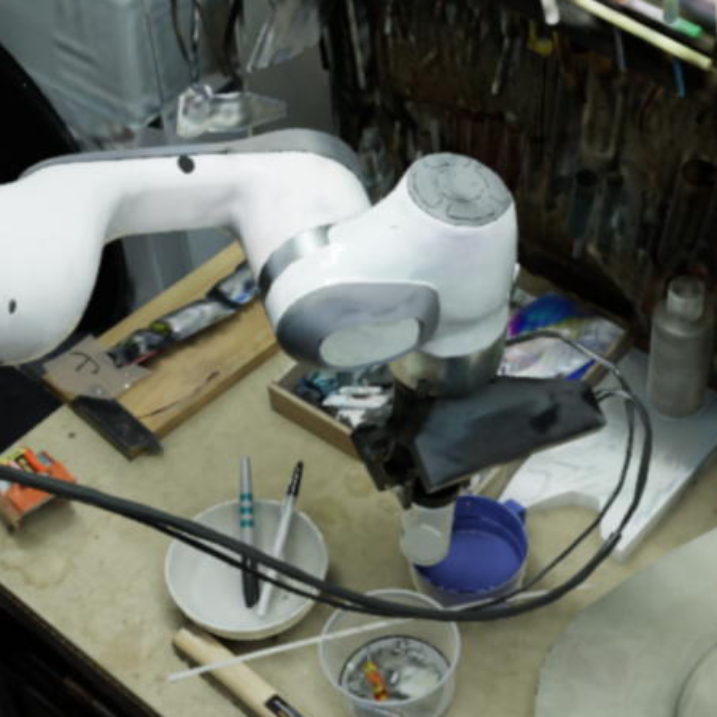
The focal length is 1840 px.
The range offset of pixel (7,91) beyond the grey bottle at (682,368) is 2.4ft.
Pixel (606,582) is at a depth of 5.4ft.
The z-distance from the camera to pixel (323,93) is 6.6ft.
Measured from the camera, pixel (361,573) is 5.4ft away.
As for pixel (352,255) and pixel (304,406), the farther away is pixel (304,406).
The distance between the lens and pixel (577,180) is 5.6ft.
